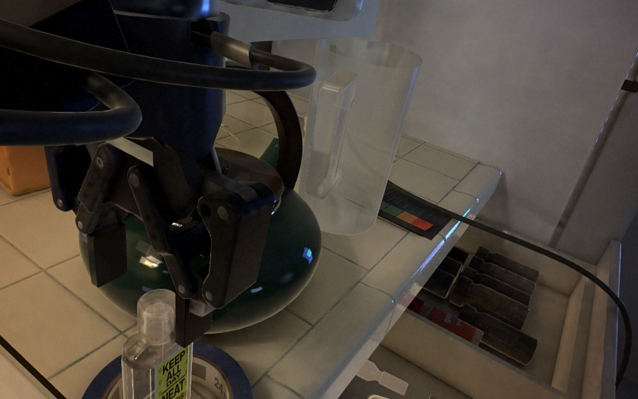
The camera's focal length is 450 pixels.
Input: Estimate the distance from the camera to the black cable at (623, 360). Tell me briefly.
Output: Approximately 60.6 cm.
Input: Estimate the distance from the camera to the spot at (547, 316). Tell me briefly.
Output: Approximately 76.8 cm.
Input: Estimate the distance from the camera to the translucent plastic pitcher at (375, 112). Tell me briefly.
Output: Approximately 45.8 cm.
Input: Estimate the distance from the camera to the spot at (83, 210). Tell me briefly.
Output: Approximately 24.6 cm.
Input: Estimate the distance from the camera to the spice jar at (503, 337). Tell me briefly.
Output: Approximately 65.3 cm.
